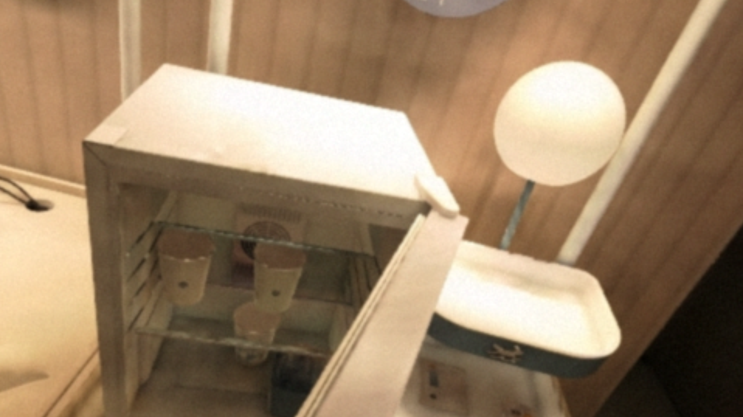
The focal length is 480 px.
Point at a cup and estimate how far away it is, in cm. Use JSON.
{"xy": [188, 282], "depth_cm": 63.9}
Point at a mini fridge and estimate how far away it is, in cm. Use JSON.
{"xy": [281, 160], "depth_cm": 52.2}
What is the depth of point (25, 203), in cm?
110.8
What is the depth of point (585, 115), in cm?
70.3
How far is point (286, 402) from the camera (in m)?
0.706
